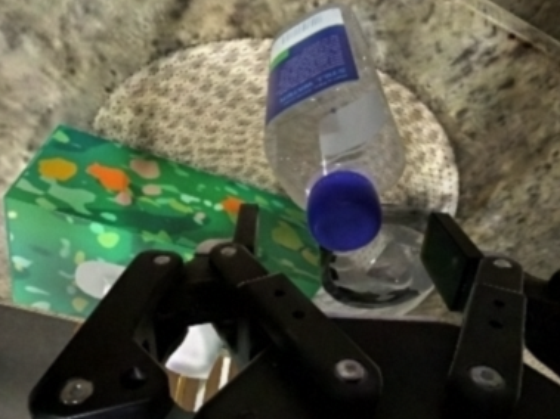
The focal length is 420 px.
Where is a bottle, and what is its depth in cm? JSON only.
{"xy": [330, 118], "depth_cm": 17.8}
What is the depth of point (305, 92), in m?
0.192
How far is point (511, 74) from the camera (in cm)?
30.3
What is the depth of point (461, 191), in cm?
37.8
